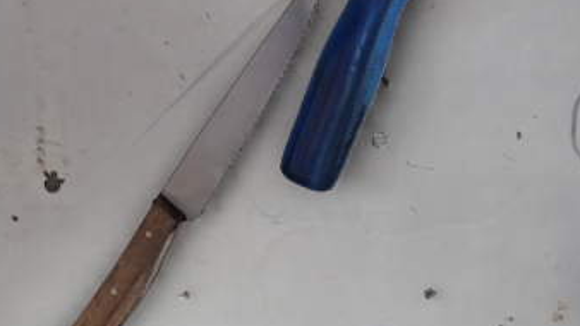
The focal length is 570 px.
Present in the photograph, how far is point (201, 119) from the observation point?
0.239 m

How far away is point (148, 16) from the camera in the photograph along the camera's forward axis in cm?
23.5

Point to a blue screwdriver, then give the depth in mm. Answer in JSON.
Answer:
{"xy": [340, 81], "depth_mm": 200}

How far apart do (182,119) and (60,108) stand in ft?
0.161

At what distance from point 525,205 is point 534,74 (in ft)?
0.164

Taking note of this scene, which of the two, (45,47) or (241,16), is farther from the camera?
(45,47)

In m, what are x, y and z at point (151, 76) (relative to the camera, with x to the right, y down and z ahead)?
(-0.050, -0.032, 0.240)

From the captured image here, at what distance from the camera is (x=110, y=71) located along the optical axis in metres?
0.243

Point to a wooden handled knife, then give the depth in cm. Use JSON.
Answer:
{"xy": [242, 96], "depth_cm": 22.8}

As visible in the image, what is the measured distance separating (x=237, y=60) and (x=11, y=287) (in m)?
0.148

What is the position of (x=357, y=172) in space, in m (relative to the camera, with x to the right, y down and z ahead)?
(0.028, 0.004, 0.228)

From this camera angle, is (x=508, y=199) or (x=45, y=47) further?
(x=45, y=47)

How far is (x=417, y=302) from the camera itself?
23.3 cm

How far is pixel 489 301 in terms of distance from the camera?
22.6 centimetres

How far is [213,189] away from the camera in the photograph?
0.237 m

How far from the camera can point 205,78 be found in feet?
0.771

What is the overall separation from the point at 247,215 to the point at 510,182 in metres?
0.108

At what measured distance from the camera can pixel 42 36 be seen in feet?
0.810
